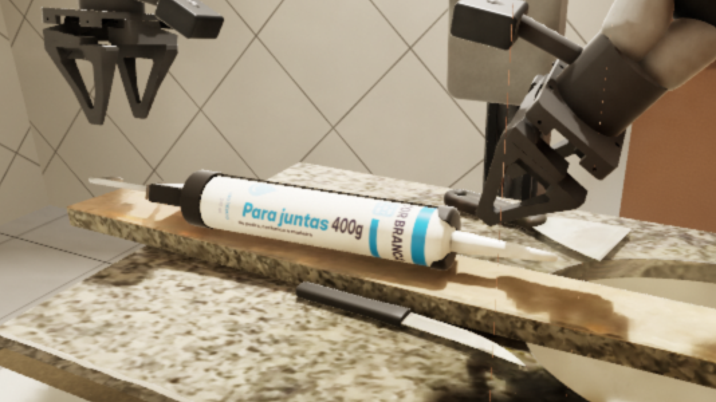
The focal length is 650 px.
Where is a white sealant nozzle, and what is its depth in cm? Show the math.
Pixel: (504, 247)
Opposite edges: (451, 240), (557, 258)
Span in pixels = sqrt((557 - 451)^2 + (258 - 240)^2) = 108 px
Physical span: about 8.3 cm
Distance = focal length * physical span / span in pixels = 650 * 8.3 / 108 = 50.0 cm
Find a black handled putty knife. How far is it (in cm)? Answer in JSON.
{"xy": [595, 243], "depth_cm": 61.3}
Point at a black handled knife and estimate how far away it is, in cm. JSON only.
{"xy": [482, 343], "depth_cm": 47.2}
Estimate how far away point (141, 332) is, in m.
0.49
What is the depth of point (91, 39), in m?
0.57
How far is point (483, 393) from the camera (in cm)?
43.1
